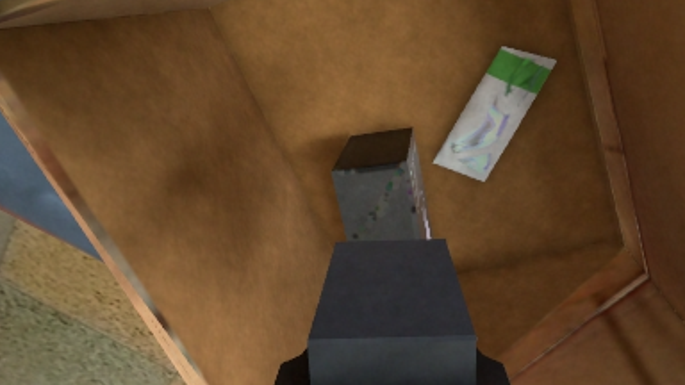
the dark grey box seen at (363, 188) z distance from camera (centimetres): 40.0
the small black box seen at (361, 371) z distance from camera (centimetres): 12.5
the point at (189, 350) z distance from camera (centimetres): 29.6
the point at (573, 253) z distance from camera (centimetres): 49.0
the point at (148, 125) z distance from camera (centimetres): 32.0
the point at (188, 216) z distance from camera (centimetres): 33.0
